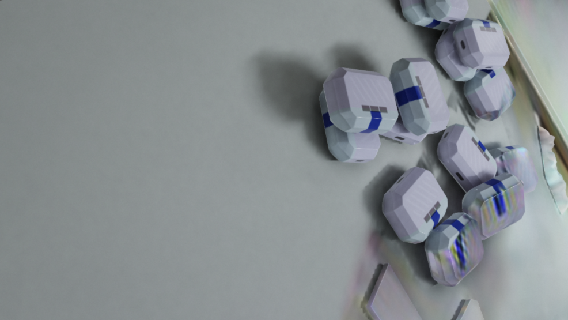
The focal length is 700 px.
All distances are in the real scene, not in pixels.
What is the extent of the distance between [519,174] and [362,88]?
8.28 inches

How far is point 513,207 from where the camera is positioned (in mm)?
560

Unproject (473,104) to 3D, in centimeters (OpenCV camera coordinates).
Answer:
(16.7, -4.9, 61.5)

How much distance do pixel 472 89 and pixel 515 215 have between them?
0.118 meters

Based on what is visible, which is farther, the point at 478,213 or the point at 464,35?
the point at 464,35

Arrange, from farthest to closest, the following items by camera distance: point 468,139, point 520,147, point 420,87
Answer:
point 520,147 → point 468,139 → point 420,87

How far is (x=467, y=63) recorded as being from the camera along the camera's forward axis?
59.2cm

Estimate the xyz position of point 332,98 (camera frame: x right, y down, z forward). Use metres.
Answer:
(0.032, -0.040, 0.462)

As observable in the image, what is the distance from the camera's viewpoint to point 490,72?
0.623m

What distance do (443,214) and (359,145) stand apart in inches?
3.77

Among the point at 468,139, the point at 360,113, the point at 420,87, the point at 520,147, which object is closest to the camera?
the point at 360,113

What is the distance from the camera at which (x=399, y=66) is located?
51.4 centimetres

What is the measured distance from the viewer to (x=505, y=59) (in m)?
0.609

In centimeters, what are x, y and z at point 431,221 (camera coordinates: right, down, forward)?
(10.7, 4.5, 50.7)

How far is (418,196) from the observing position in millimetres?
507

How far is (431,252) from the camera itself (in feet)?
1.655

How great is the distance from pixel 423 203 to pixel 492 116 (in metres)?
0.152

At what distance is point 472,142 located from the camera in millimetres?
572

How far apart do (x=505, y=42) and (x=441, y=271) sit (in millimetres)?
230

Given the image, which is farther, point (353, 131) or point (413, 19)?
point (413, 19)

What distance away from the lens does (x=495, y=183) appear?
552 millimetres

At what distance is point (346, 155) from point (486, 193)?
135 millimetres

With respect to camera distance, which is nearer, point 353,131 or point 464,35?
point 353,131
